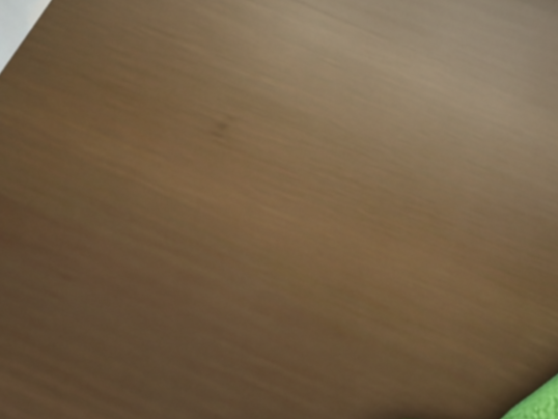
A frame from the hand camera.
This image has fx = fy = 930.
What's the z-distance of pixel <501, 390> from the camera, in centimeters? roughly 24.3 centimeters
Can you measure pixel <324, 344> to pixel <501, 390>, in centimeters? roughly 4.8 centimeters
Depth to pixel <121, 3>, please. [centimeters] roughly 29.7 centimeters
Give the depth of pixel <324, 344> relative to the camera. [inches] roughly 9.7 inches
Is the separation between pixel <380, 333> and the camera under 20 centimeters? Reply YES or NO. NO
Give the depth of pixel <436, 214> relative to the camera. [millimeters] roughly 267 millimeters
